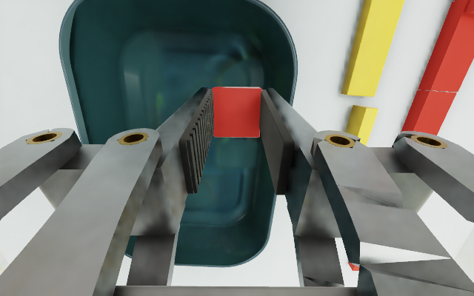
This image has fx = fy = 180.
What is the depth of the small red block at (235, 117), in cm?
10.3
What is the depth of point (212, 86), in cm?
18.5
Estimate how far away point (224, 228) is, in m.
0.24
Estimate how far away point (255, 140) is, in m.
0.20
